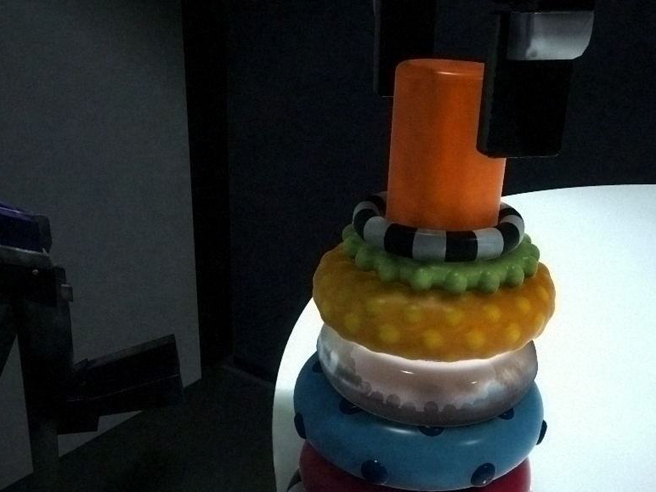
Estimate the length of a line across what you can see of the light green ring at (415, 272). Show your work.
Physical size ≈ 6.4 cm
Edges: (346, 255), (537, 267)
Size in pixels = √((537 - 346)² + (267 - 255)²) = 191 px
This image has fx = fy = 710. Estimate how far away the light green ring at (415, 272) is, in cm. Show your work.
Depth = focal length × physical size / size in pixels = 710 × 6.4 / 191 = 23.8 cm
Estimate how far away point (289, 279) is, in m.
2.040
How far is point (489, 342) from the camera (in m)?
0.222
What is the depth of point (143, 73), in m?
1.792
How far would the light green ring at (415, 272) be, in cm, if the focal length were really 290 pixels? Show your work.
Depth = focal length × physical size / size in pixels = 290 × 6.4 / 191 = 9.7 cm
